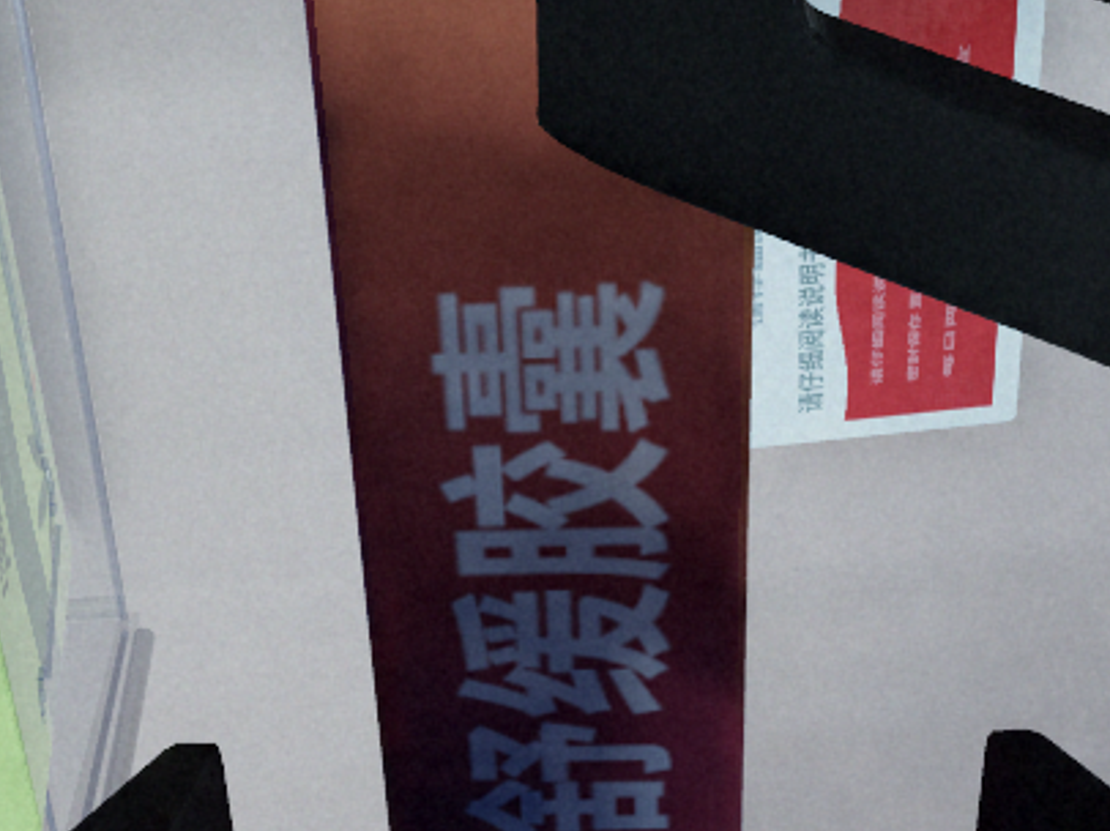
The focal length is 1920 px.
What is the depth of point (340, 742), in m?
0.376
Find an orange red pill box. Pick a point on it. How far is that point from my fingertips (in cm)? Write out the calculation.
Where the fingertips would meet: pixel (602, 816), depth ≈ 11.8 cm
Orange red pill box: pixel (586, 731), depth ≈ 10.9 cm
Forward = object depth - fingertip depth = 10.9 - 11.8 = -0.9 cm
Right of the fingertips ≈ -0.1 cm
Down from the fingertips ≈ -0.7 cm
Total distance = √(forward² + right² + down²) = √((-0.9)² + (-0.1)² + (-0.7)²) = 1.1 cm
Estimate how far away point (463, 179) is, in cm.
9.2
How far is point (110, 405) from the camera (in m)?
0.335
